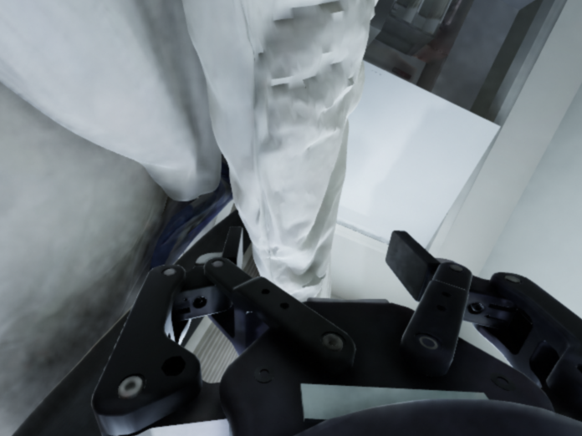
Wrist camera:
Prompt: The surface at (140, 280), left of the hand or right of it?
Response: left

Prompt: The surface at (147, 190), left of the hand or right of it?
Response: left

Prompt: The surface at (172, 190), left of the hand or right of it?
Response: left

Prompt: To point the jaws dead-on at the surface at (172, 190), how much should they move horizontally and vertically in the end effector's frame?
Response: left 13.5 cm / down 1.5 cm

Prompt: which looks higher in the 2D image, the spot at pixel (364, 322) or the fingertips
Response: the fingertips

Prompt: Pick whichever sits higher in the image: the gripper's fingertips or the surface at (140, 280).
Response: the gripper's fingertips

